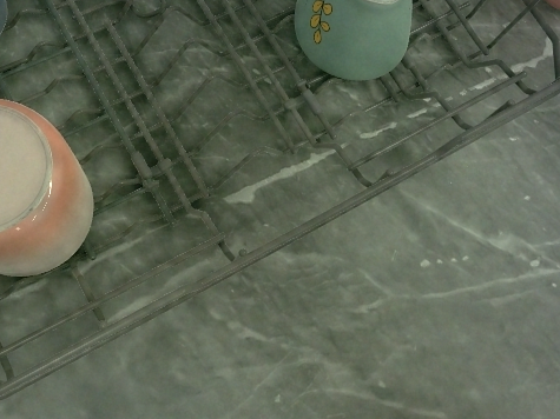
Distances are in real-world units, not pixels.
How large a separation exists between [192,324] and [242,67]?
7.32 inches

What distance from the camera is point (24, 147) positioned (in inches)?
12.52

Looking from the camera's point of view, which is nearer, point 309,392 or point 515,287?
point 309,392

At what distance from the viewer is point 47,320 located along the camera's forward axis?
0.393m

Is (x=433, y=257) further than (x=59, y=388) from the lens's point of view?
Yes

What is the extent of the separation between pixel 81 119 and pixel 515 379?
0.348 metres

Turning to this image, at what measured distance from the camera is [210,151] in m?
0.446

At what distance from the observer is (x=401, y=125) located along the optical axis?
48.2 centimetres

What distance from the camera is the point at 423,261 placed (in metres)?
0.456

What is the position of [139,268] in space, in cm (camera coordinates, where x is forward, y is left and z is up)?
(41.4, 9.3, -3.9)

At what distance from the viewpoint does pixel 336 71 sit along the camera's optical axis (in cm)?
45.4

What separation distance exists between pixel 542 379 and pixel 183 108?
308 millimetres

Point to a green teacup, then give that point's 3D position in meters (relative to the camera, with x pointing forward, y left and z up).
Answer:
(363, 11), at (0.415, -0.054, 0.129)

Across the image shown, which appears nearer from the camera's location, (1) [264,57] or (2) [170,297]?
(2) [170,297]

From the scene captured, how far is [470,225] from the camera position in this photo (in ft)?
1.547

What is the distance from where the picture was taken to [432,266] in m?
0.457

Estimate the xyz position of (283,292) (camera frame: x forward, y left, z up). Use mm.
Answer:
(430, -2, -56)

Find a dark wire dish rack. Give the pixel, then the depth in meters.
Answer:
[389,178], 0.375 meters

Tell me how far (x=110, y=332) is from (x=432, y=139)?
0.288 m
